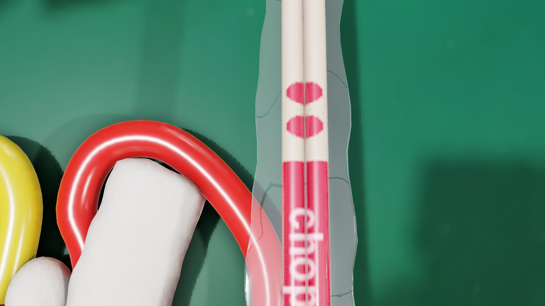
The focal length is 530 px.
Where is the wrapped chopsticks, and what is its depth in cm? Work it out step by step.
Pixel: (298, 272)
Edge pixels: (252, 193), (351, 193)
Size in pixels = 351 - 252 = 99 px
Actual size: about 1.9 cm
Distance from the camera = focal length * actual size / size in pixels = 530 * 1.9 / 99 = 10.2 cm
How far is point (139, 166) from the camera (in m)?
0.125
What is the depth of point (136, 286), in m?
0.121
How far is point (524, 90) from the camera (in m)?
0.149
